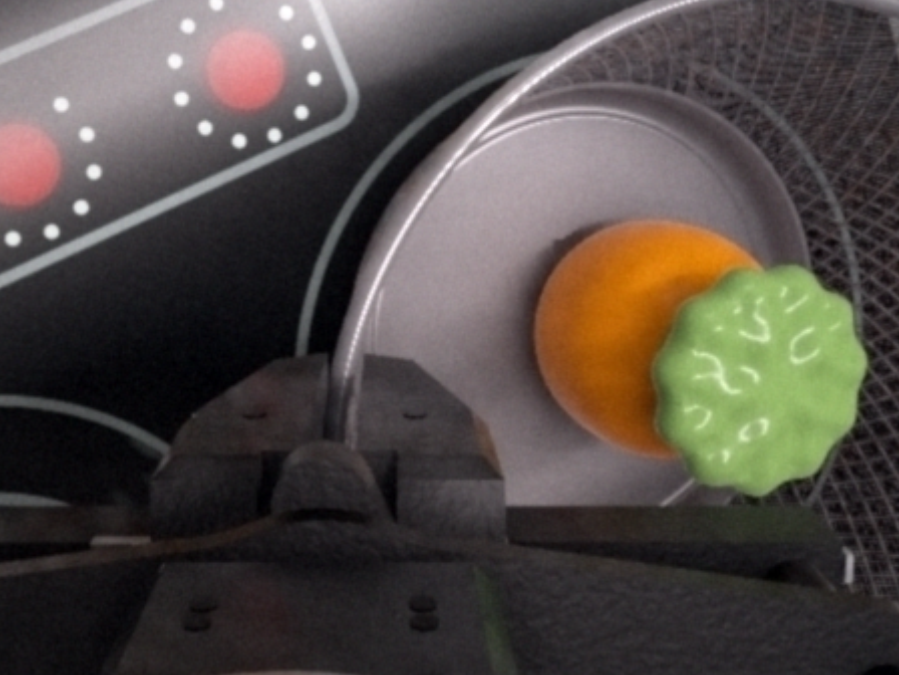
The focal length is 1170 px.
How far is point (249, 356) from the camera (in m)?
0.201
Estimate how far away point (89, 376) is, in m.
0.193
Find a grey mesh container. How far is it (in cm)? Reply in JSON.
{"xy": [446, 290], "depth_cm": 20.6}
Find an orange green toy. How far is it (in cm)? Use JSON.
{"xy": [629, 354], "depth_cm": 18.3}
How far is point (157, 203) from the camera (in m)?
0.192
